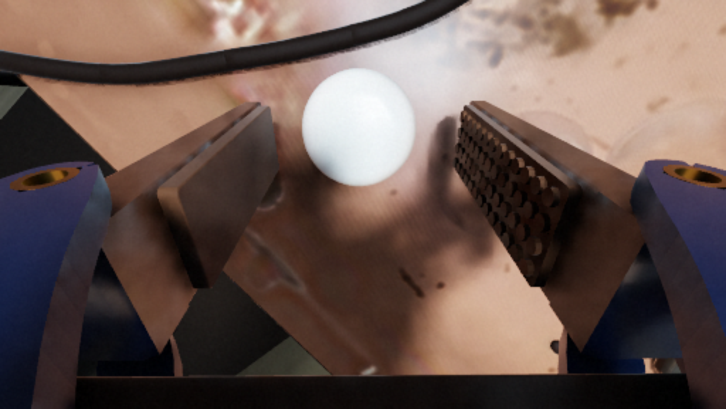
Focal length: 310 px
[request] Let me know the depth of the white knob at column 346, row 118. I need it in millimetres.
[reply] 94 millimetres
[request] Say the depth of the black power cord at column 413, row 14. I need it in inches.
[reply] 3.8 inches
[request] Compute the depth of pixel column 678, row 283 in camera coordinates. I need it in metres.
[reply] 0.024 metres
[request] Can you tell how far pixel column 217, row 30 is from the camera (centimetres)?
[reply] 10.3 centimetres
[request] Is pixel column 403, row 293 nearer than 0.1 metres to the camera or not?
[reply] no
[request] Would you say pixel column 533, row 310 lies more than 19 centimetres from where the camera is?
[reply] no
